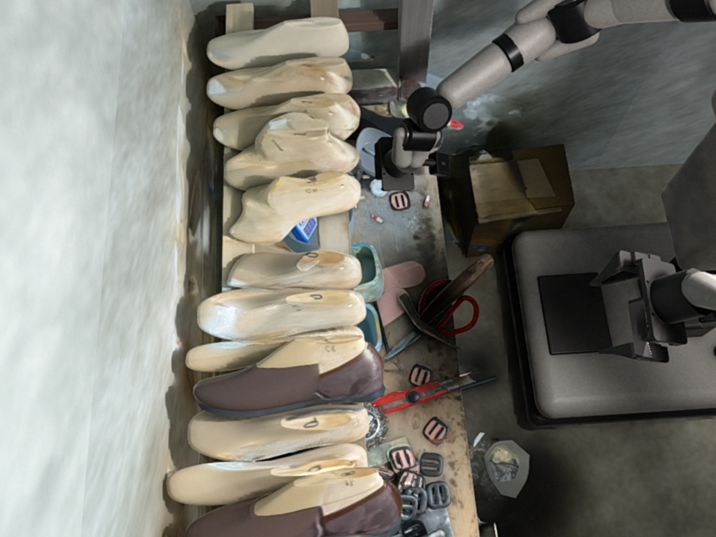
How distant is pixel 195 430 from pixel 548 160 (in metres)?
1.175

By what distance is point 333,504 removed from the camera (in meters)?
0.930

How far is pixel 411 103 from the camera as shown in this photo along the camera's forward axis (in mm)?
1201

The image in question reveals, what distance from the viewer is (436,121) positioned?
3.899 feet

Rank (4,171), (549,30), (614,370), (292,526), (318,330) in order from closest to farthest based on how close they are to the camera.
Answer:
(4,171), (292,526), (318,330), (549,30), (614,370)

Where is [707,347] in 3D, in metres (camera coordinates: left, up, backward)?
(-0.821, -0.186, -1.672)

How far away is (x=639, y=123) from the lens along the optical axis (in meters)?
1.869

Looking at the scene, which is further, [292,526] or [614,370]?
[614,370]

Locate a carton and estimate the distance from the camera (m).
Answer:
(506, 195), 1.763 m

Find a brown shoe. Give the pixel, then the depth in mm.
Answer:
(320, 518), 930 mm

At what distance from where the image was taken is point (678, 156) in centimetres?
204.5

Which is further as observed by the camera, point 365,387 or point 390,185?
point 390,185

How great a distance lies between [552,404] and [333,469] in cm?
84.4

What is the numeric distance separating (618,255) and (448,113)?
0.429m

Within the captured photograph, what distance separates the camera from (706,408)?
166.9 centimetres

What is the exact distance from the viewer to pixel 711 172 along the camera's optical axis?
43.55 inches

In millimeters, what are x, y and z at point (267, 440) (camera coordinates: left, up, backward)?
(127, -241, -998)

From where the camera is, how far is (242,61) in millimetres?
1261

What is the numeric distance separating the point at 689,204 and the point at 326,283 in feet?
2.044
